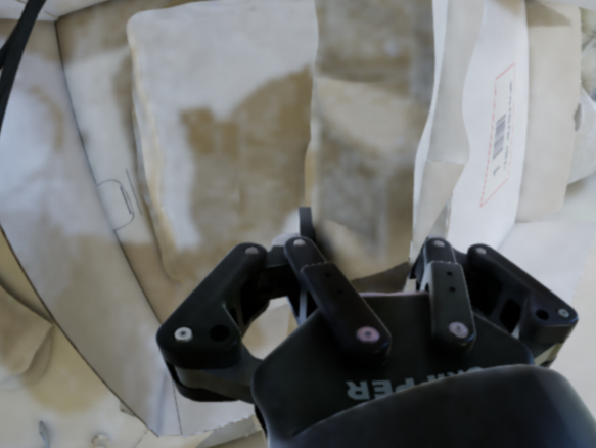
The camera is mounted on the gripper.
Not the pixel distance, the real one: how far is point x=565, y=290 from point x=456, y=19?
422 mm
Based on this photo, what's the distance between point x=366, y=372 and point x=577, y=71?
603 mm
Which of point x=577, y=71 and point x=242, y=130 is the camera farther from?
Point x=577, y=71
